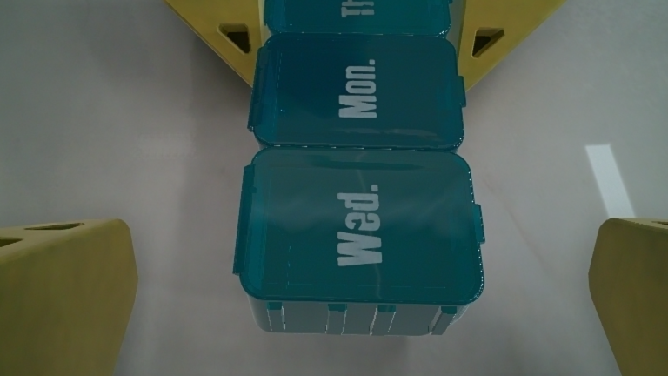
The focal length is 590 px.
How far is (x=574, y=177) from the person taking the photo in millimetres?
137

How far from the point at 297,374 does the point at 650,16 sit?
13.5 cm

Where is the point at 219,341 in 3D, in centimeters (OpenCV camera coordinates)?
(-2.3, 3.0, 11.7)

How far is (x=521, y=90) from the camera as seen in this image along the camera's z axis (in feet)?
0.491

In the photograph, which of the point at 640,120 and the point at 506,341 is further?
the point at 640,120

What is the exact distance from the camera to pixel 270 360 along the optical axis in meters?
0.115

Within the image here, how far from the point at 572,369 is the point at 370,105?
0.064 m

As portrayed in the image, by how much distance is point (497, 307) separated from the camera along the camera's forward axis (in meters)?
0.121

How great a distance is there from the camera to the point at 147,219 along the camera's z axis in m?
0.130

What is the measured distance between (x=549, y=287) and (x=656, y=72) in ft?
0.230

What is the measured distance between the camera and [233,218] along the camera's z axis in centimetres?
13.1

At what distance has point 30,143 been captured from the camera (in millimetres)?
140

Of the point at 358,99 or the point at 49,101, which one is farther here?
the point at 49,101

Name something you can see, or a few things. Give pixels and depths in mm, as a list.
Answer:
- teal pill organizer (339, 81): 114 mm

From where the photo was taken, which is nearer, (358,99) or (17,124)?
(358,99)

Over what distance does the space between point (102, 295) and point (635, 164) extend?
0.119 metres

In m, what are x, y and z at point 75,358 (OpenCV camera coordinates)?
(-0.035, 0.023, 0.080)

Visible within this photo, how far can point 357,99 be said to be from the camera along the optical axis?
0.111 metres
